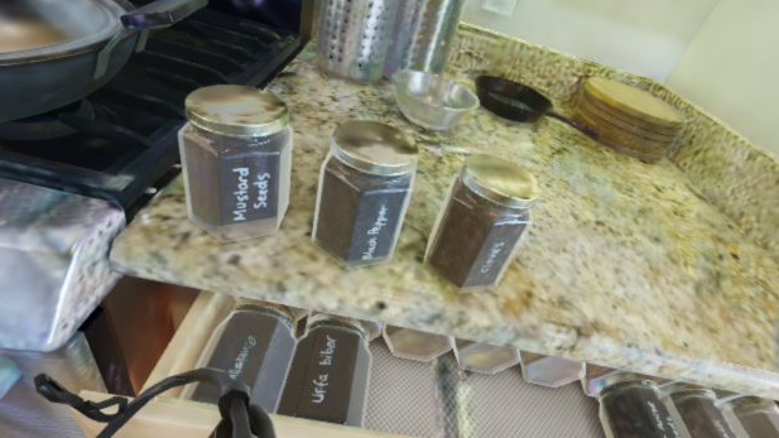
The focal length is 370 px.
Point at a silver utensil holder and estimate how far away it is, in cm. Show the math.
Position in the image: (357, 41)
Opposite edges: (320, 6), (393, 22)
Size in pixels = √((393 − 320)² + (22 − 6)²) = 75 px
Real size ≈ 11.5 cm
Depth = focal length × real size ÷ size in pixels = 370 × 11.5 ÷ 75 = 56.7 cm
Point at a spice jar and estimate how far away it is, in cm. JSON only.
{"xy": [645, 431], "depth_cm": 35.7}
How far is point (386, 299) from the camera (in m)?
0.29
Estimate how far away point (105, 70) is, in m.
0.28
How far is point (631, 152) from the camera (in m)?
0.69
